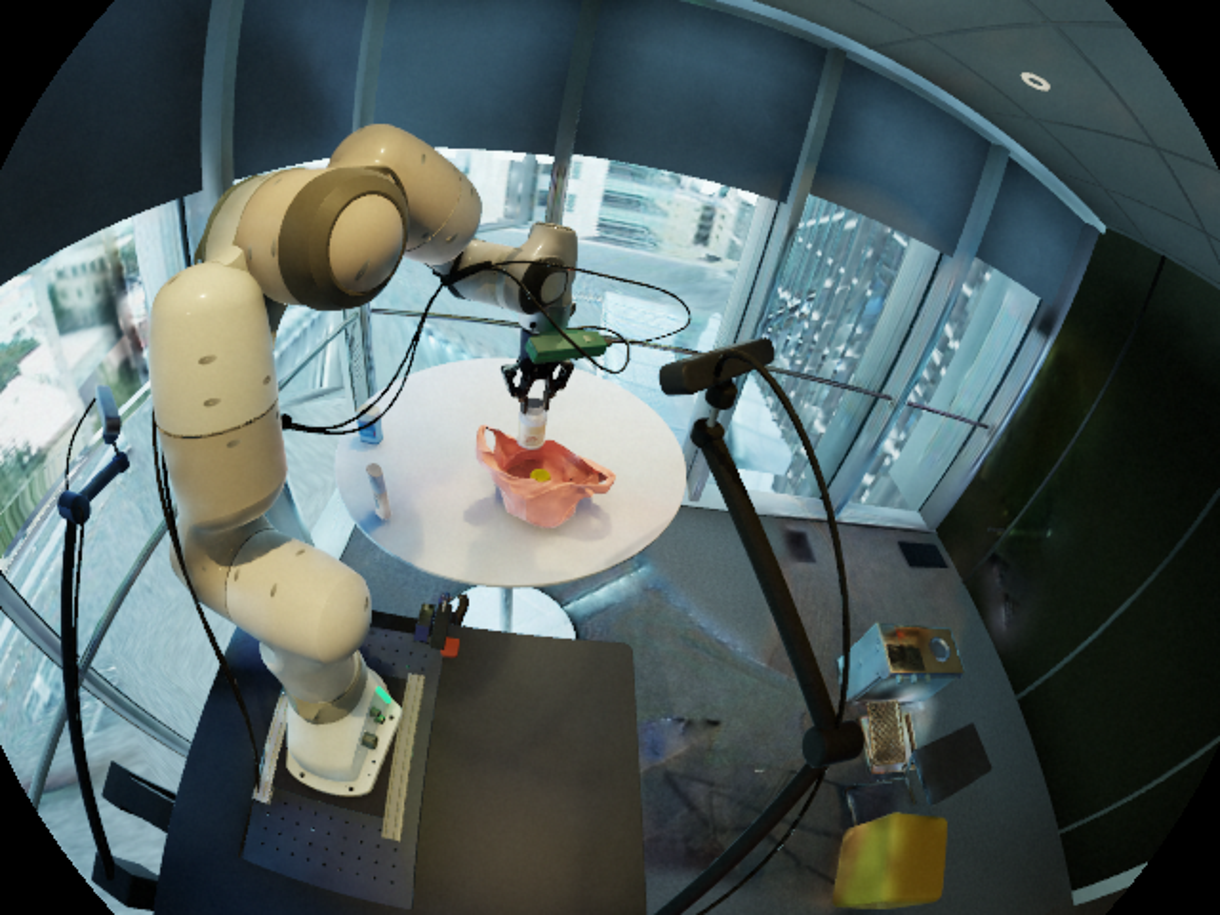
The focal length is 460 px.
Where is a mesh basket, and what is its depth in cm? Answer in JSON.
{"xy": [883, 725], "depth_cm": 157.5}
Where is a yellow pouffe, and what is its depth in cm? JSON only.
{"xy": [896, 860], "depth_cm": 90.9}
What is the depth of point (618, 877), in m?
0.47
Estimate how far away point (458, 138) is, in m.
1.54
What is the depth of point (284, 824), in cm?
39.6
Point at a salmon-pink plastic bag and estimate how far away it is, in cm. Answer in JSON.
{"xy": [519, 500], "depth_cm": 89.2}
